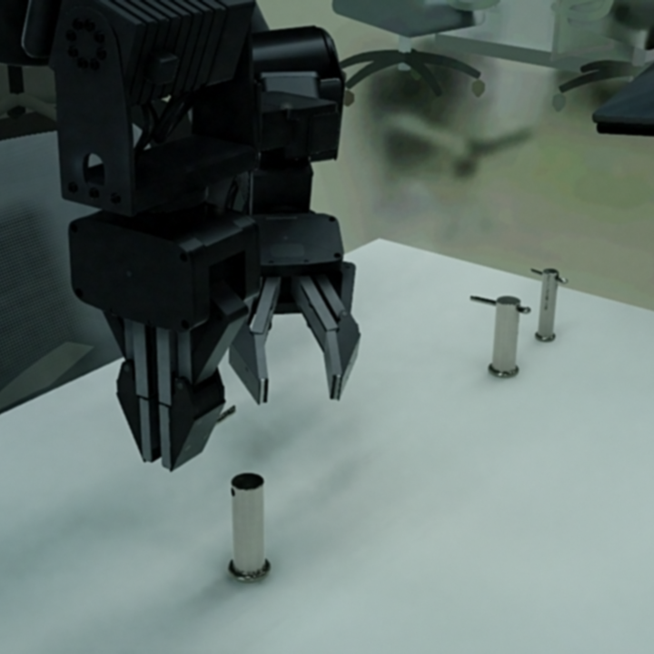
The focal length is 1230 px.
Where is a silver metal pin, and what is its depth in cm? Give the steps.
Pixel: (244, 558)
Endpoints: (248, 473), (248, 582)
Size in pixels = 582 - 473 = 109 px
True size ≈ 6.7 cm
Distance = focal length × true size / size in pixels = 1230 × 6.7 / 109 = 75.6 cm
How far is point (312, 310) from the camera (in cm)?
83.8
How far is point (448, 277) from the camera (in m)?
1.213
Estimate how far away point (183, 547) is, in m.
0.778
